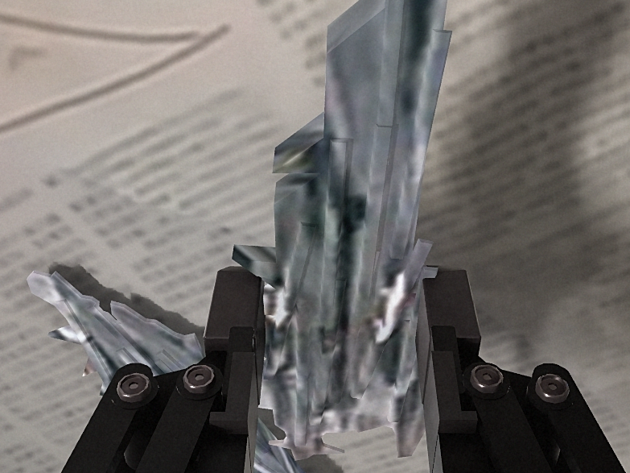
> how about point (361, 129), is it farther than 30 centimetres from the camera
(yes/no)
no
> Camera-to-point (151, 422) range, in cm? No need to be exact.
13 centimetres
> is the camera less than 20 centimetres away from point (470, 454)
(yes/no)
yes
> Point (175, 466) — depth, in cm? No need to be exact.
12 centimetres
